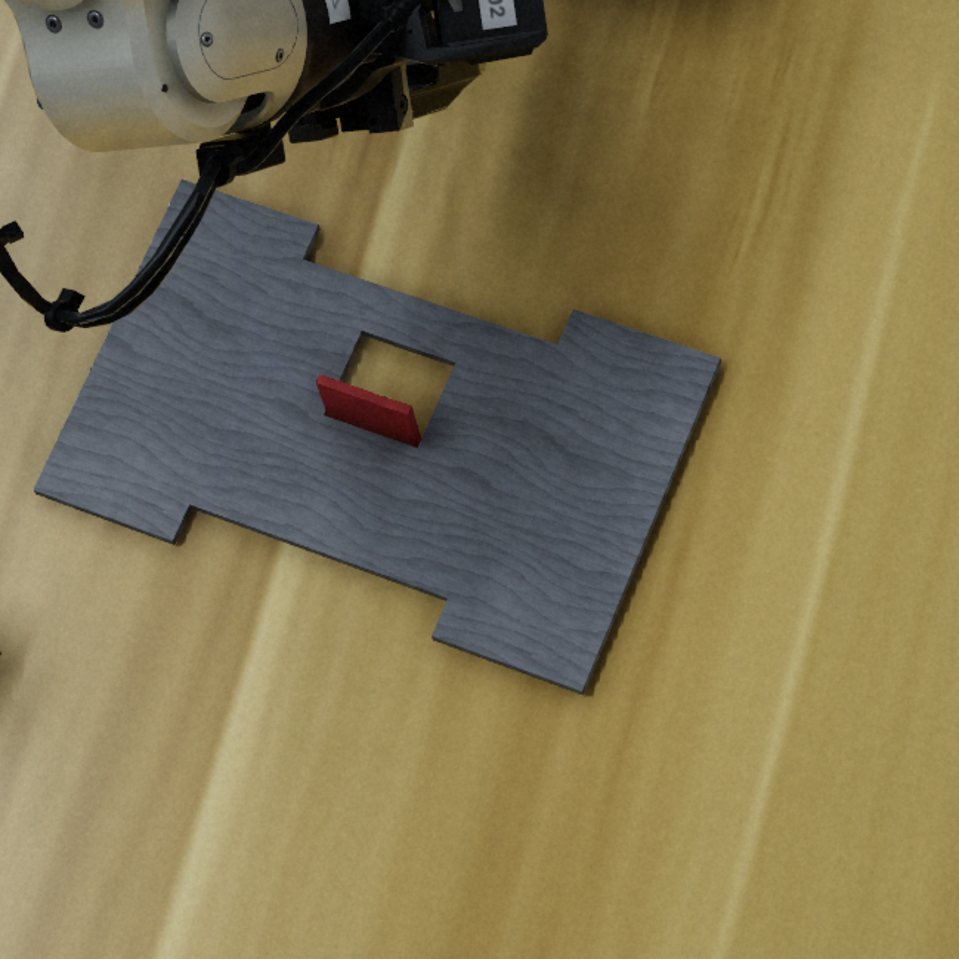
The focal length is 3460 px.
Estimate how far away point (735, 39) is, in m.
1.146
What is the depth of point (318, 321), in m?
1.127
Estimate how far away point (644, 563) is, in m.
1.080
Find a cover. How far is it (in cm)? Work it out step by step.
Pixel: (229, 367)
Opposite edges: (110, 327), (652, 527)
Span in pixels = √((652 − 110)² + (527 − 327)²) = 578 px
True span ≈ 19.0 cm
Distance = focal length × true span / span in pixels = 3460 × 19.0 / 578 = 113.7 cm
